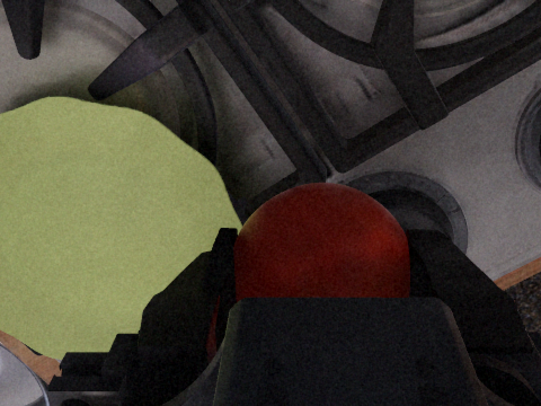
Prompt: Which would the camera see as farther away: the spot at x=508, y=58 or the spot at x=487, y=374?
Response: The spot at x=508, y=58 is farther.

Prompt: Please determine whether the spot at x=458, y=59 is closer to the camera than the spot at x=379, y=293.
Response: No

Prompt: Camera distance of the spot at x=79, y=167?
Response: About 0.181 m.

Prompt: What depth does the camera see the spot at x=49, y=157 at?
Response: Estimated at 0.180 m.

Prompt: I'd like the distance from the camera to the spot at x=80, y=224.
Response: Around 0.188 m.

